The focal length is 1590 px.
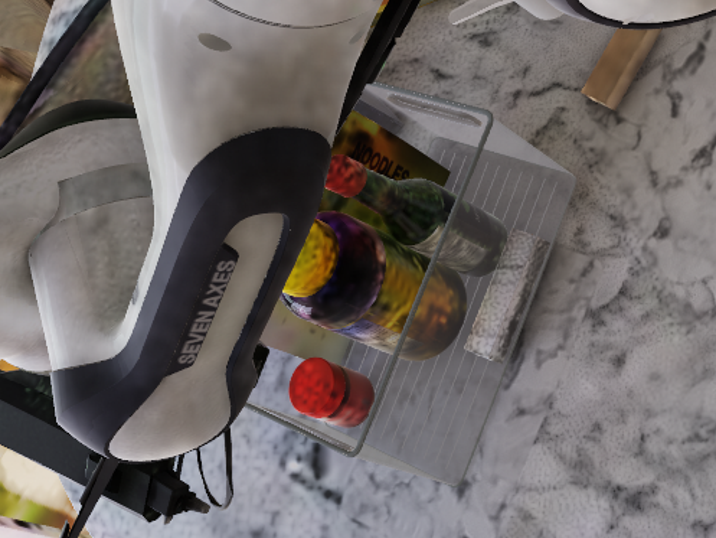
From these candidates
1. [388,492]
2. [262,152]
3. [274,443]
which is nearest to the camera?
[262,152]

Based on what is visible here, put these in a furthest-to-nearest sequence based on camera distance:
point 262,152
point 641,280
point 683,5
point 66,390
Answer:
point 641,280 > point 66,390 > point 262,152 > point 683,5

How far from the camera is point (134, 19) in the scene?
0.61 m

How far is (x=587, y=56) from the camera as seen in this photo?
1187 millimetres

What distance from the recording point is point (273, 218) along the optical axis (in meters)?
0.65

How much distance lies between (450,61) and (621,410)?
1.098 feet

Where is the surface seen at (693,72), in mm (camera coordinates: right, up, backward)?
(238, 139, -1127)

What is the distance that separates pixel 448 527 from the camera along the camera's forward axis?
45.19 inches

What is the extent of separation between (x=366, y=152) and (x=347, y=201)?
0.126 feet

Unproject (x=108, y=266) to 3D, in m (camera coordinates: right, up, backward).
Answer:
(-0.118, 0.001, -0.757)

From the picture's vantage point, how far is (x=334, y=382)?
1.18 m

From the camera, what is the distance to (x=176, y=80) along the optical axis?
0.60m

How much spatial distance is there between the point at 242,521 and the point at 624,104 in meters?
0.44

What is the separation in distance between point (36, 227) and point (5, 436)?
0.21 metres

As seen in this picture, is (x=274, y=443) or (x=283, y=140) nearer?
(x=283, y=140)

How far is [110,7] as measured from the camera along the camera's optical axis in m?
1.39

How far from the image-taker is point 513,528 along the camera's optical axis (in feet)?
3.66

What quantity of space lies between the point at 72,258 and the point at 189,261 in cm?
13.0

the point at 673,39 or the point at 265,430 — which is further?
the point at 265,430

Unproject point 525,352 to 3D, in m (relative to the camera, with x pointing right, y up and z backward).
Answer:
(0.121, -0.060, -1.149)

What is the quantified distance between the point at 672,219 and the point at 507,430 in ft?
0.62

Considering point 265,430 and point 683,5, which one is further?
point 265,430

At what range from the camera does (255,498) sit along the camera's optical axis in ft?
4.15
